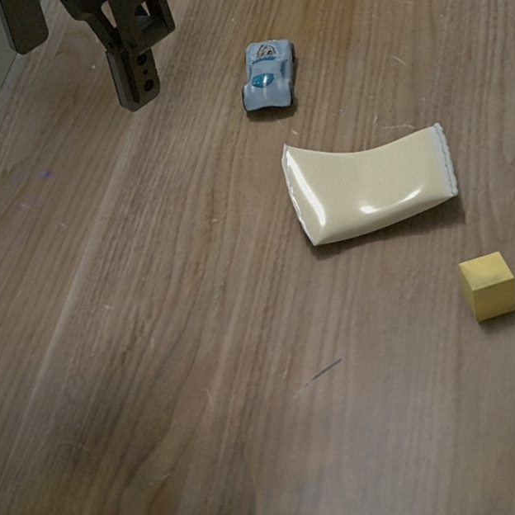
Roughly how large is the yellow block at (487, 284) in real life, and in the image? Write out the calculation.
True span ≈ 3.4 cm
Endpoints: (479, 257), (497, 315)
Apparent span = √((497 − 479)² + (315 − 257)²) = 61 px
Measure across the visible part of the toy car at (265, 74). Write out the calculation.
True span ≈ 3.1 cm
Endpoints: (246, 74), (292, 74)
Apparent span = 292 − 246 = 46 px
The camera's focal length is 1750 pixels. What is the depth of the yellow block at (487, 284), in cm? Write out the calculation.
Distance = focal length × true span / apparent span = 1750 × 3.4 / 61 = 97.5 cm
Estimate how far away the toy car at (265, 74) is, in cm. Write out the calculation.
Distance = focal length × true span / apparent span = 1750 × 3.1 / 46 = 117.9 cm
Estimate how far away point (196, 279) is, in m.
1.060
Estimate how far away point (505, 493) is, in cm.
89.7
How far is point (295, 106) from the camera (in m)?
1.172
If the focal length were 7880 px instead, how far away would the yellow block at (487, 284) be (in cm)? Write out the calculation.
Distance = focal length × true span / apparent span = 7880 × 3.4 / 61 = 439.2 cm
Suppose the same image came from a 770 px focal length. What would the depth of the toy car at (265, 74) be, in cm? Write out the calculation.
Distance = focal length × true span / apparent span = 770 × 3.1 / 46 = 51.9 cm
